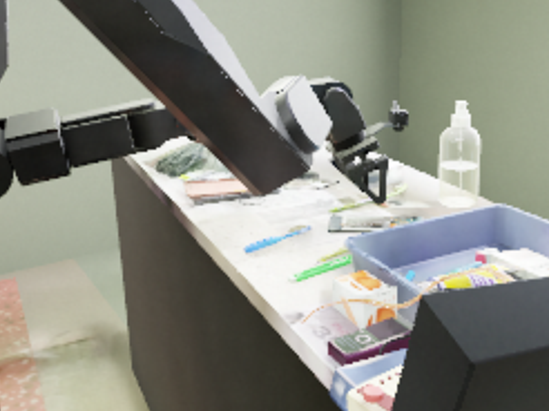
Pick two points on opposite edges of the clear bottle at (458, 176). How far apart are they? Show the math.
Real span ≈ 14.4 cm
Opposite edges: (457, 207), (461, 127)
Span in pixels = sqrt((461 - 457)^2 + (207 - 127)^2) = 80 px
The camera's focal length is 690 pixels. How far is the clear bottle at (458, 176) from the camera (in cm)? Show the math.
Distance from the camera = focal length * real span / span in pixels = 690 * 14.4 / 80 = 124.2 cm
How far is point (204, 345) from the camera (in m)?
1.31
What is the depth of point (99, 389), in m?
2.13
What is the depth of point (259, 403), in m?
1.04
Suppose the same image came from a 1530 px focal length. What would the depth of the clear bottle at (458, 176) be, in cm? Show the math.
Distance from the camera = focal length * real span / span in pixels = 1530 * 14.4 / 80 = 275.4 cm
